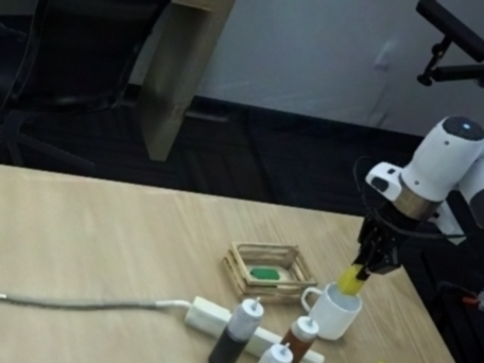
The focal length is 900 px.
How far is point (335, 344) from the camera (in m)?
1.770
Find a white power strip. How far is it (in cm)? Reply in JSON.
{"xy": [214, 314], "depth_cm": 164.3}
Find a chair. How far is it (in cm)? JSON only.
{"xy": [33, 80], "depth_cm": 250.0}
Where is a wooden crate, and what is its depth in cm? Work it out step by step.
Pixel: (290, 292)
Opposite edges: (225, 270), (313, 275)
Size in pixels = √((313 - 225)² + (275 - 270)²) = 88 px
Actual size ≈ 17.9 cm
Distance = focal length · actual size / size in pixels = 900 · 17.9 / 88 = 183.1 cm
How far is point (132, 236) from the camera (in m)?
1.813
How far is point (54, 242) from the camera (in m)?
1.723
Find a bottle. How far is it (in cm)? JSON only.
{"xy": [236, 345], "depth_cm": 155.8}
